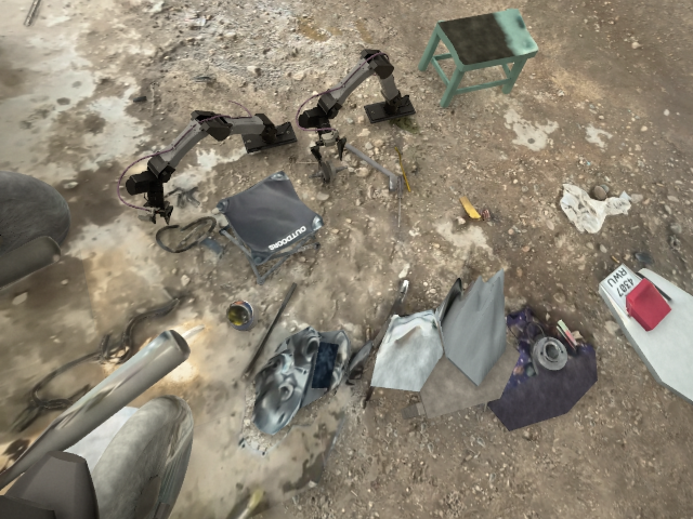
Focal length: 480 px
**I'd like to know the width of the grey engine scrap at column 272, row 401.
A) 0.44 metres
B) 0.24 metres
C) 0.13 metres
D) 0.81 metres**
B

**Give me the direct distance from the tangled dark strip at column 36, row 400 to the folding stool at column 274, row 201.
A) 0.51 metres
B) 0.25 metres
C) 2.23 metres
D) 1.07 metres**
D

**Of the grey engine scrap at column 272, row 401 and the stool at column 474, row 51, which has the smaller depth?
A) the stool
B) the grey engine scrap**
B

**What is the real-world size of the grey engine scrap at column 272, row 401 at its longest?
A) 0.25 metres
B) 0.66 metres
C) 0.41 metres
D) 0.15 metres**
C

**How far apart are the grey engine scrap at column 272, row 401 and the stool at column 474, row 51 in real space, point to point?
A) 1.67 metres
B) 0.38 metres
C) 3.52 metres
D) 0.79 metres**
A

